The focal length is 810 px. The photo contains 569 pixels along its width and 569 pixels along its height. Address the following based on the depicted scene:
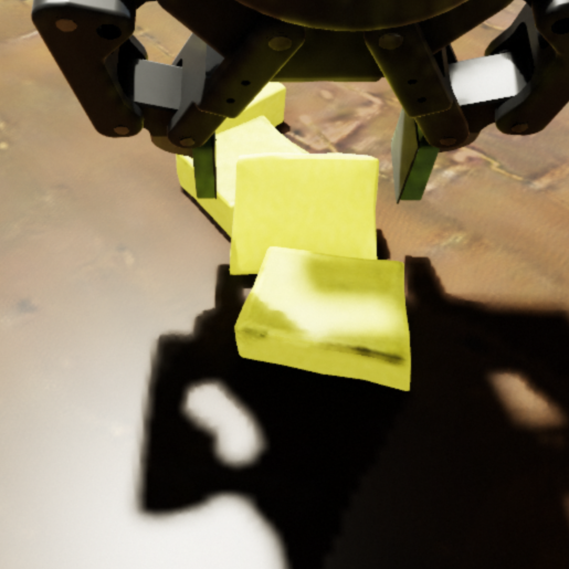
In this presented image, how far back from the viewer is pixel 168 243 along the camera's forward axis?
1.003 feet

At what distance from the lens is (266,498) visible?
0.774ft

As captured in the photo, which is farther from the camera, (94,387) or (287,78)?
(94,387)

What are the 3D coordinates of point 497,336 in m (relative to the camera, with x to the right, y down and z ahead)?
(0.069, 0.016, 0.275)

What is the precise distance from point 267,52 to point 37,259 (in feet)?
0.506

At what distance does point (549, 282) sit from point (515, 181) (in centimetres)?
5.6

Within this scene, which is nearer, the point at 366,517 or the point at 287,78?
the point at 287,78

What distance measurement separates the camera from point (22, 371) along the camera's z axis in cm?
26.6

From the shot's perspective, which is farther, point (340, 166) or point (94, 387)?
point (340, 166)

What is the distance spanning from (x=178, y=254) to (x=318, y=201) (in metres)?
0.057

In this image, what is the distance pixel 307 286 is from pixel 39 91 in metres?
0.192

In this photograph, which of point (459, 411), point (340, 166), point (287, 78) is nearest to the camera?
point (287, 78)

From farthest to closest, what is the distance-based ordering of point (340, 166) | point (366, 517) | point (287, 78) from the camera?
point (340, 166)
point (366, 517)
point (287, 78)

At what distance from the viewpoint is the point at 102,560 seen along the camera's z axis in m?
0.224

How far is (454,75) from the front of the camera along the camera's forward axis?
9.14 inches

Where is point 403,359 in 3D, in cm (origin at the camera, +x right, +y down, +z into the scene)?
(3.5, 2.2, 25.2)

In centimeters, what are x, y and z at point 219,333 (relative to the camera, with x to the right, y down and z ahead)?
(-2.2, 1.6, 27.6)

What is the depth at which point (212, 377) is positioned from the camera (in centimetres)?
26.4

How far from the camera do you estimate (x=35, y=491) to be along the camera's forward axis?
0.778 feet

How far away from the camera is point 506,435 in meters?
0.250

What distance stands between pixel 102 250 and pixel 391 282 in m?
0.110

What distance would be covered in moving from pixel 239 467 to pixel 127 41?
0.417 ft

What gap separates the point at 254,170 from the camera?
280 mm
